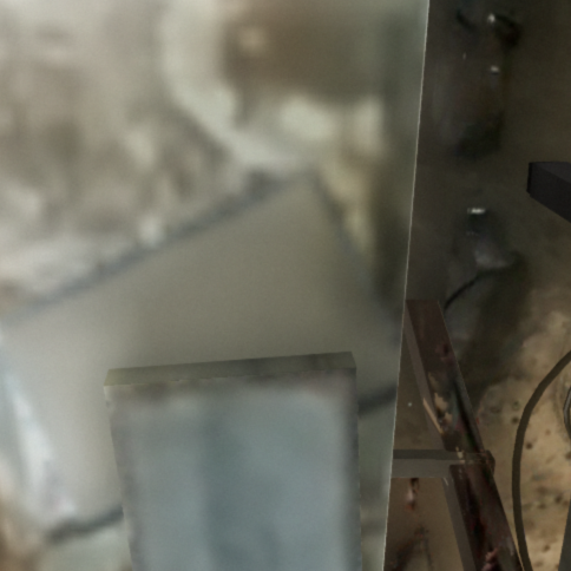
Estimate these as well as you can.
The point at 348,529 appears at a camera distance of 102 mm.
From where the picture was taken, the point at 289,435 is about 96 mm away.
Measured point to point, the point at 559,170 and the point at 282,531 are 883 mm apart.
Depth-wise, of the point at 156,445 and the point at 559,170, the nearer is the point at 156,445.
